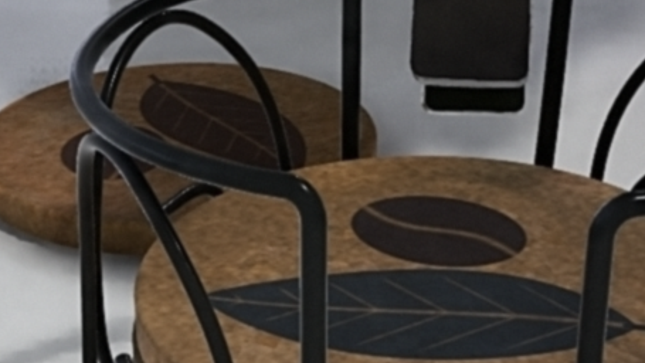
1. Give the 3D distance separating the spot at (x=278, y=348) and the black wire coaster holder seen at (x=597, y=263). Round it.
6 cm
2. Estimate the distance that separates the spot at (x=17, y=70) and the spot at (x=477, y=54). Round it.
20 cm
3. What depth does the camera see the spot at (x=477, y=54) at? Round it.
34 cm
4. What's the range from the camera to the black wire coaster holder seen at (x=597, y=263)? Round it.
24 cm
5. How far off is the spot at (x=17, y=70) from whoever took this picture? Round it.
51 cm
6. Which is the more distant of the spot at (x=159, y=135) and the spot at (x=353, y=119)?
the spot at (x=159, y=135)
